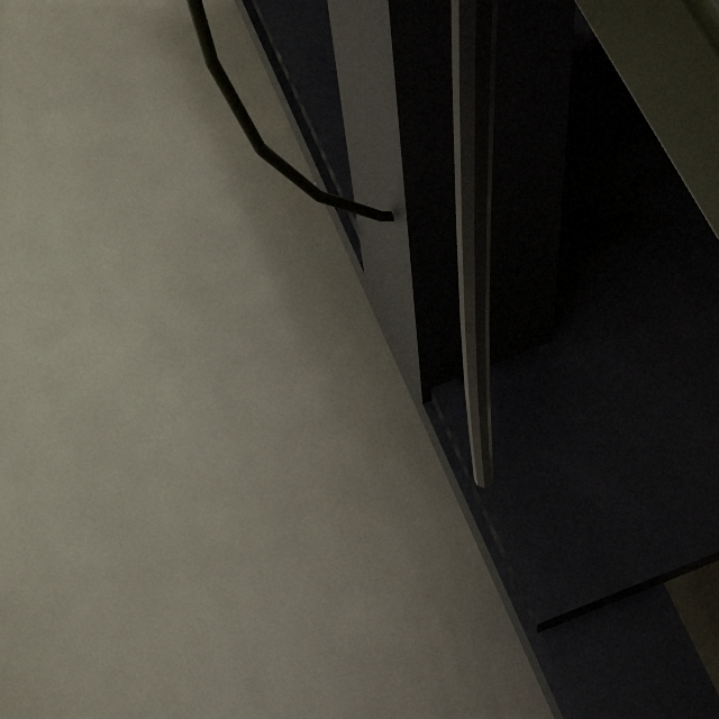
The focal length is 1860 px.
[INFO] farther from viewpoint the point at (375, 134) vs the point at (121, 100): The point at (121, 100)
[INFO] the point at (464, 252) range from camera: 266 millimetres
[INFO] the point at (464, 252) to the point at (163, 225) straight line: 862 millimetres
[INFO] distance camera to the point at (80, 175): 1136 millimetres
[INFO] the point at (61, 484) depth estimate: 1045 millimetres
